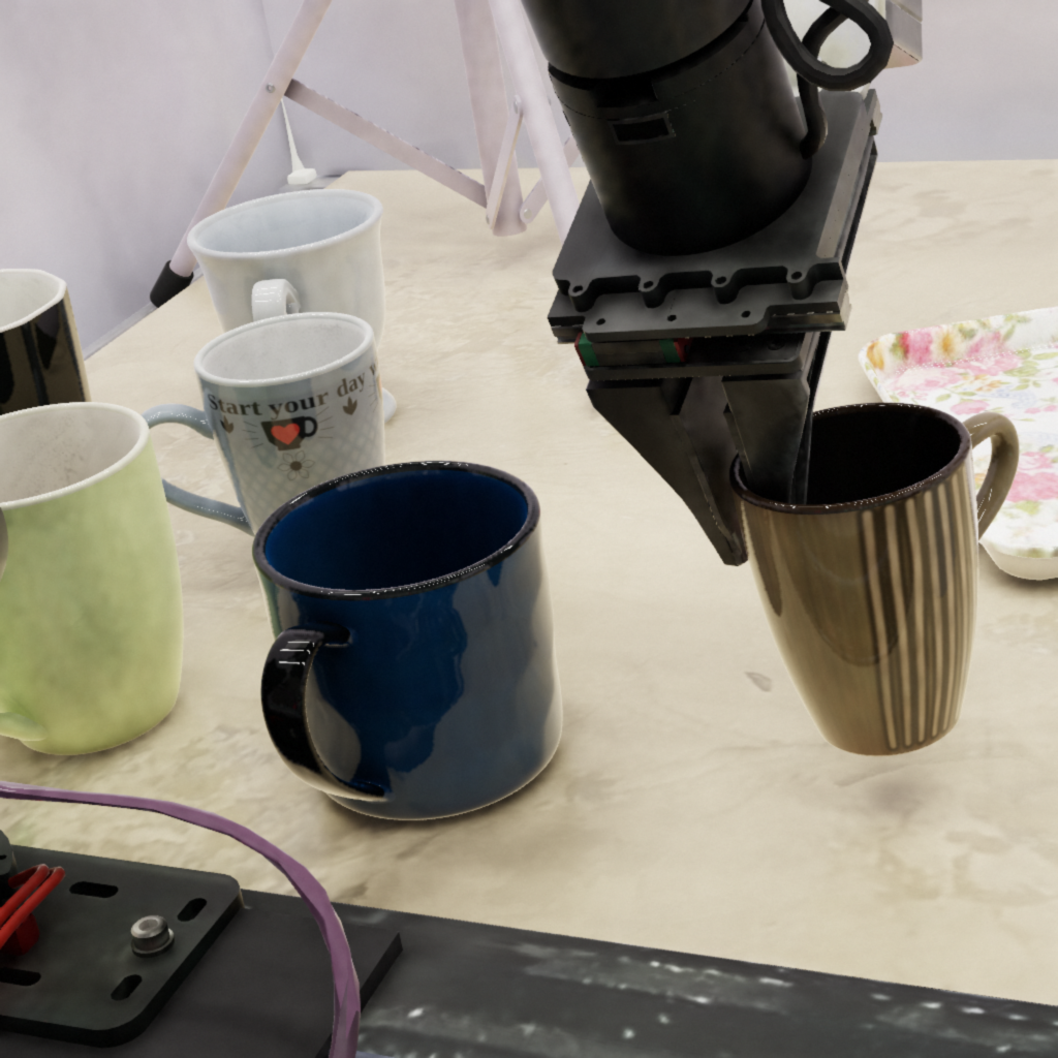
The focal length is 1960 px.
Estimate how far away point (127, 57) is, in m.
1.159
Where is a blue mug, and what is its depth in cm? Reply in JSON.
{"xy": [364, 600], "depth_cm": 56.6}
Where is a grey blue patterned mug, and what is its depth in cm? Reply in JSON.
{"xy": [321, 416], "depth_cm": 72.7}
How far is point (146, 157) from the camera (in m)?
1.180
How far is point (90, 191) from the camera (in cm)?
113.2
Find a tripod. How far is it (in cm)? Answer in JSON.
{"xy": [485, 92], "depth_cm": 102.4}
